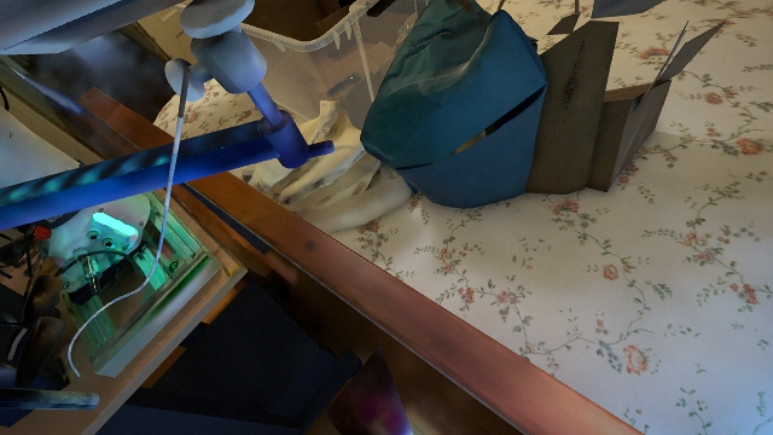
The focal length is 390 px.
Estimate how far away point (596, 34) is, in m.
0.40
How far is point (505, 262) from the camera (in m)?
0.59
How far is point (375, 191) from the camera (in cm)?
70.4
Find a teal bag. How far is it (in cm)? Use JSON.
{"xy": [545, 108], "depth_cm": 49.6}
